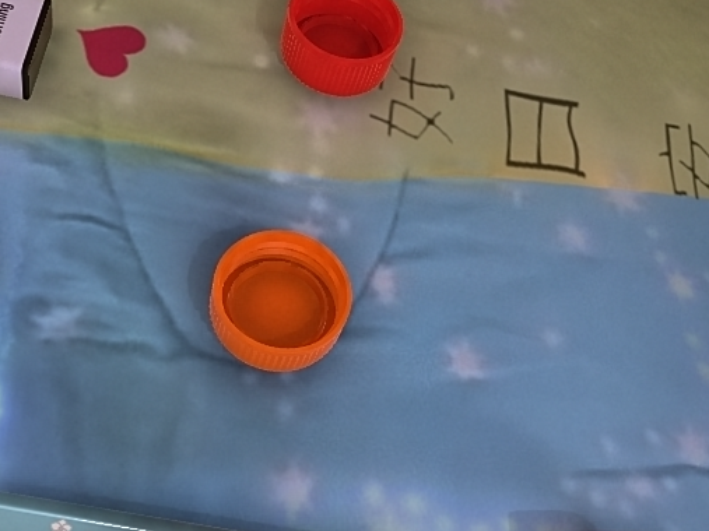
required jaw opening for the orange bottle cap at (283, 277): 3.1cm.
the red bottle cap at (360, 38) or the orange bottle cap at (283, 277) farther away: The red bottle cap.
